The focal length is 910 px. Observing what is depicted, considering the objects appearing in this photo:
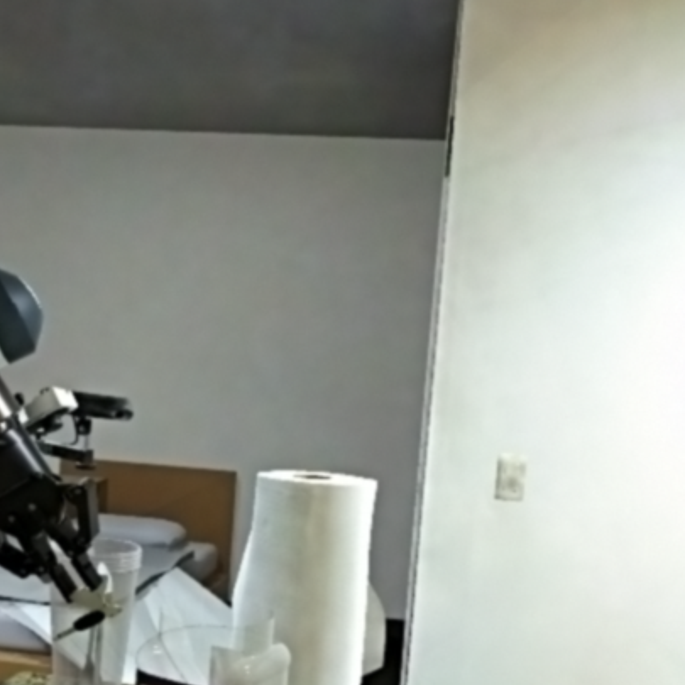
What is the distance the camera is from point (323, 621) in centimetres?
93.4

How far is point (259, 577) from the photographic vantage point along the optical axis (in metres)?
0.964

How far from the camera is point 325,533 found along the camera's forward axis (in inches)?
36.99

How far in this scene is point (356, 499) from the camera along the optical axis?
96.0cm

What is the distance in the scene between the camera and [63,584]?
2.774 feet

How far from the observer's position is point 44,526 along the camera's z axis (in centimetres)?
82.8

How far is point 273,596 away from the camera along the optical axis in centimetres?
94.9
